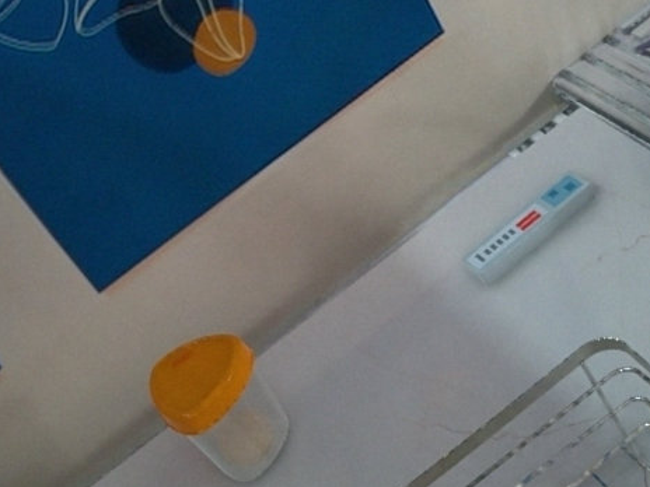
Which is farther out, the spot at <104, 469> or the metal wire dish rack at <583, 351>? The spot at <104, 469>.
Distance from camera: which is greater, the spot at <549, 118> or the white rectangular bar at <520, 241>? The spot at <549, 118>.
Is the spot at <24, 115> more distant from the camera than 0.9 meters? Answer yes or no. Yes.
What distance separates the spot at <251, 212> from the camera? Measure in m. 1.34 meters.
Tell me how far into the scene the spot at <279, 398> sits, measured from the camera. Measure in m. 1.28 meters.
